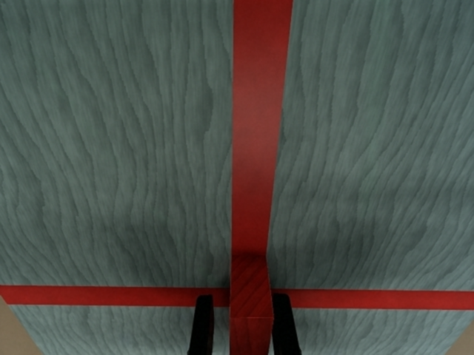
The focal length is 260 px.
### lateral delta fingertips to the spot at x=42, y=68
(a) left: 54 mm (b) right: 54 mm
a

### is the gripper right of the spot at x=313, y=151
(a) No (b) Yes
a

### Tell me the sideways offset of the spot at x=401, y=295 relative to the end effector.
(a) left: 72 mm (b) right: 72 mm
b

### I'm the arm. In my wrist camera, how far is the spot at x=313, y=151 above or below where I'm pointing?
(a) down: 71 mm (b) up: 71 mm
b

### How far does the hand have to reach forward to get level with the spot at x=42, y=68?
5 mm

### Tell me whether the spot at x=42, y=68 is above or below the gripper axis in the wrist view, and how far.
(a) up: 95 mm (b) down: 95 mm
a

